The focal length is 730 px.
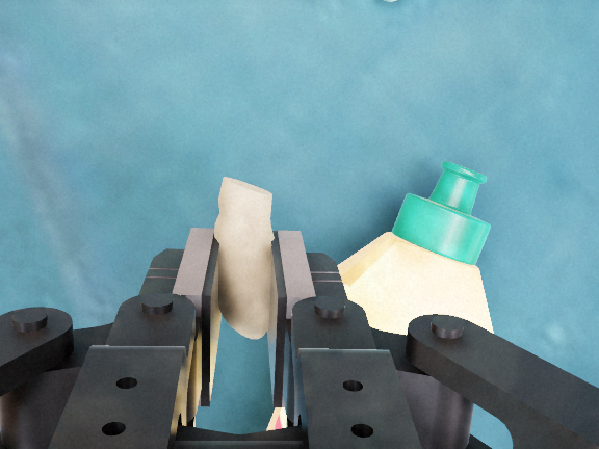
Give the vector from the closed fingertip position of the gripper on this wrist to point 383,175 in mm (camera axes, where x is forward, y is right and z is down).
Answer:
(105, 42, -30)

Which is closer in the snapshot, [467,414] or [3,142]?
[467,414]

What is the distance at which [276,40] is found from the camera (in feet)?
0.82

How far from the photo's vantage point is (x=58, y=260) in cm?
25.5

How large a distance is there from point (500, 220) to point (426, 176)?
1.29 inches

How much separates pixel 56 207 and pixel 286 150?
8.2cm

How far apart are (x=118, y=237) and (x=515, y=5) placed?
162mm

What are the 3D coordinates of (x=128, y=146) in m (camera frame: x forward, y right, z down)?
(0.252, -0.059, -0.027)

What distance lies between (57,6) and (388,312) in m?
0.15

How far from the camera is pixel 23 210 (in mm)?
252

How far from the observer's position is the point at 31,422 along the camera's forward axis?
0.11m

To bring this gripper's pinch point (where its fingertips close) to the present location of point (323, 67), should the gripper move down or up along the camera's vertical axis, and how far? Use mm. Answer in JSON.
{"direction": "up", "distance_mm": 68}

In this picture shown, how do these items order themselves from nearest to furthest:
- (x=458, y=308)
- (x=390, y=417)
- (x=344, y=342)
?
(x=390, y=417), (x=344, y=342), (x=458, y=308)

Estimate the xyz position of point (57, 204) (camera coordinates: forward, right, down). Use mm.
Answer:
(253, -84, -7)

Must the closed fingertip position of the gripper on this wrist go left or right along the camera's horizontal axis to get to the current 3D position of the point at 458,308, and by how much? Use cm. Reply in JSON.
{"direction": "right", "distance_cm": 5.9}

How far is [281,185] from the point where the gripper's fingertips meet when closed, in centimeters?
10.6

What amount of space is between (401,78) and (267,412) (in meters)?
0.13

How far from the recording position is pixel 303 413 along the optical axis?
8.6 centimetres

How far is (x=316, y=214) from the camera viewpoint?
26.1 centimetres

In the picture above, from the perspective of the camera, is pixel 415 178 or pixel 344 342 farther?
pixel 415 178

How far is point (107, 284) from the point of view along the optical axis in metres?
0.26

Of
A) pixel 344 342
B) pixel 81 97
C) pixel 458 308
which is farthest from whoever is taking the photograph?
pixel 81 97

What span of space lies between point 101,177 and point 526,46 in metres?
0.16

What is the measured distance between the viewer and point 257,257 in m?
0.15

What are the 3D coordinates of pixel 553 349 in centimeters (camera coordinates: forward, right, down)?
(27.6, 9.7, 4.8)

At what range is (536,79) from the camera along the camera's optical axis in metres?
0.26
